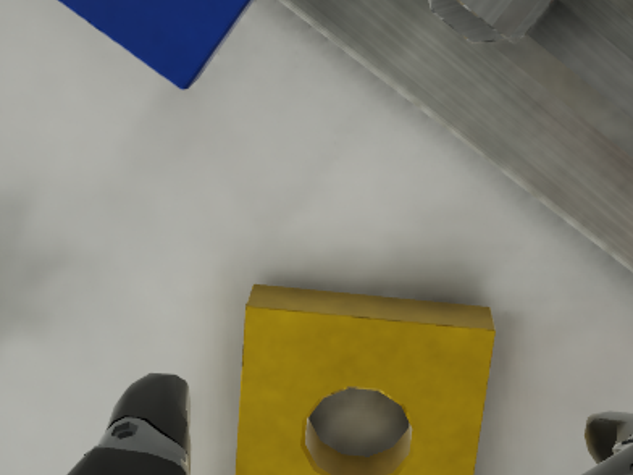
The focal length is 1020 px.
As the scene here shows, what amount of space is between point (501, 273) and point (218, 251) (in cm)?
6.8

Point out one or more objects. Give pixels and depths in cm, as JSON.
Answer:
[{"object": "yellow rectangular plate", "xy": [435, 344], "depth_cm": 23.6}]

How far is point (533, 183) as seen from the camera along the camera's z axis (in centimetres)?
22.5

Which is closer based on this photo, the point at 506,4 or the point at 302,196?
the point at 506,4

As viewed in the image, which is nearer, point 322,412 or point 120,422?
point 120,422

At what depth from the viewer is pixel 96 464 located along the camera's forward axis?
0.531 feet

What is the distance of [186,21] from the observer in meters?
0.168

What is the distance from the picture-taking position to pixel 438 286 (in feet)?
0.809

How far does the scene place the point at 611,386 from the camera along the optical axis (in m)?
0.252

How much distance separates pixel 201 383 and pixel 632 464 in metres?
0.146

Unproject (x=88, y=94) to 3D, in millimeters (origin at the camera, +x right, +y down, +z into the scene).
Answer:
(-52, -33, 237)

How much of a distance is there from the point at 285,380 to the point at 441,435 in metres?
0.040

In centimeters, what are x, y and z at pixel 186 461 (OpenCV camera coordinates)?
(-2.1, 3.7, 16.9)

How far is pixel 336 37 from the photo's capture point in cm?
21.8

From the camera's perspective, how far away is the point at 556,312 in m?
0.247

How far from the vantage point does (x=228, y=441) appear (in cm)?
26.5
